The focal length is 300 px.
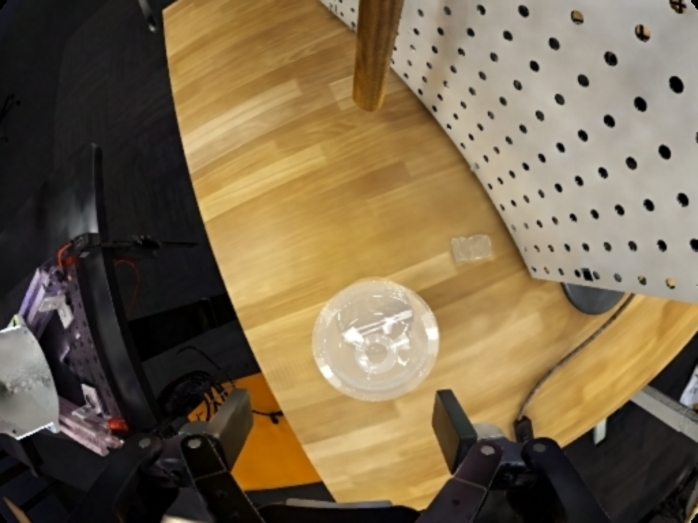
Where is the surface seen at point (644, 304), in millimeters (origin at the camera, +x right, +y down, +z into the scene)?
(435, 63, 279)

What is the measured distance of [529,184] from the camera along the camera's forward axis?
0.210 m

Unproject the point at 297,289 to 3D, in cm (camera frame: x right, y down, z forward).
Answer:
(-5.4, 3.0, 31.2)

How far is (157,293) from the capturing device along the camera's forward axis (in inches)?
43.81

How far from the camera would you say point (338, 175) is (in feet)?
0.999

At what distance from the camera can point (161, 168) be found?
43.05 inches

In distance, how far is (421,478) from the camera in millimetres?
310

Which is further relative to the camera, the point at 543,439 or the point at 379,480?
the point at 379,480

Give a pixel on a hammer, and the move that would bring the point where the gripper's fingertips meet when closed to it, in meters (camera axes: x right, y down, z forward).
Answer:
(376, 40), offset (0.021, -0.212, 0.018)

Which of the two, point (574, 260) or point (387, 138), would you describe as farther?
point (387, 138)

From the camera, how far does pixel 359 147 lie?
302 millimetres

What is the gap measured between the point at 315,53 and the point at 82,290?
43.0 cm

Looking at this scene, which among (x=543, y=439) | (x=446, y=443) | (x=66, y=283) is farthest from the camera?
(x=66, y=283)

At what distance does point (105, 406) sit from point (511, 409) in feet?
1.782

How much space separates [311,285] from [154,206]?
116.9 centimetres

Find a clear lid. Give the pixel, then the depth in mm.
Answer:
[398,334], 193 mm

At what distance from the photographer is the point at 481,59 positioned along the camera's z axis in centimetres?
16.4

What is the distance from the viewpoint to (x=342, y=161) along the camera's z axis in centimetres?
30.4

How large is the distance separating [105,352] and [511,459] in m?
0.449
